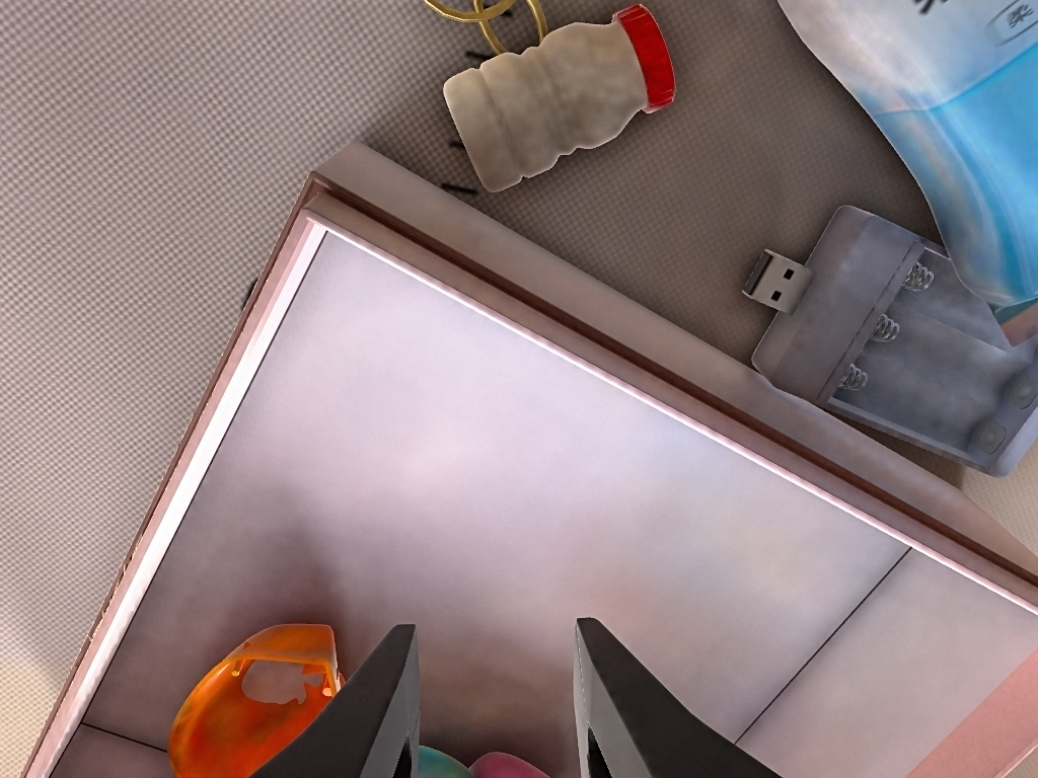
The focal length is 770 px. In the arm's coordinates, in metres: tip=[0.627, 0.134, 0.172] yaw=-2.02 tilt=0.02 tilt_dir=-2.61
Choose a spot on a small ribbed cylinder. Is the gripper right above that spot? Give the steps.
Small ribbed cylinder: pixel (587, 91)
Spot straight below the gripper: (480, 388)
Gap right in the picture ≈ 0.022 m
Gap up in the picture ≈ 0.074 m
Picture right, in the arm's axes = (cos(yaw), sin(yaw)) = (cos(-2.02), sin(-2.02)) = (-0.434, -0.901)
Picture up, in the arm's axes = (-sin(yaw), cos(yaw)) = (0.901, -0.434)
Move = gap right × picture right + gap up × picture up = 0.022 × (-0.434, -0.901) + 0.074 × (0.901, -0.434) = (0.057, -0.052) m
New position = tip + move = (0.627, 0.134) + (0.057, -0.052) = (0.684, 0.082) m
Distance to move = √(0.057² + (-0.052)²) = 0.077 m
Lined up (within 0.02 m)? 0.077 ≥ 0.02, so no
